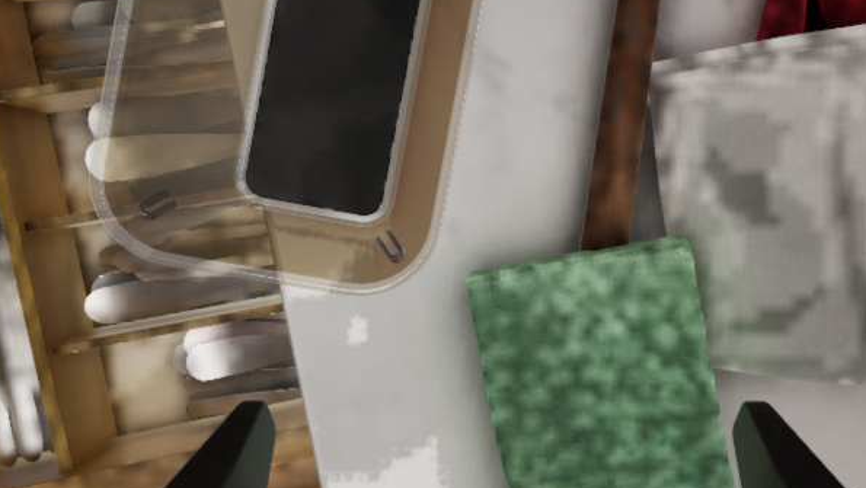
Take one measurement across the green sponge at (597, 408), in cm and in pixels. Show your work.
Actual span ≈ 6.8 cm
Endpoints: (493, 429), (714, 386)
Apparent span = √((714 - 493)² + (429 - 386)²) = 225 px
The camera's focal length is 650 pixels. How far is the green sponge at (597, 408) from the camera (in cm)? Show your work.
Depth = focal length × actual span / apparent span = 650 × 6.8 / 225 = 19.6 cm
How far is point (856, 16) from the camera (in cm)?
19.9
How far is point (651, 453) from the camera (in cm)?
19.6
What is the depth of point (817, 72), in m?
0.180
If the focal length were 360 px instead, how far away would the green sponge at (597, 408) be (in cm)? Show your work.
Depth = focal length × actual span / apparent span = 360 × 6.8 / 225 = 10.9 cm
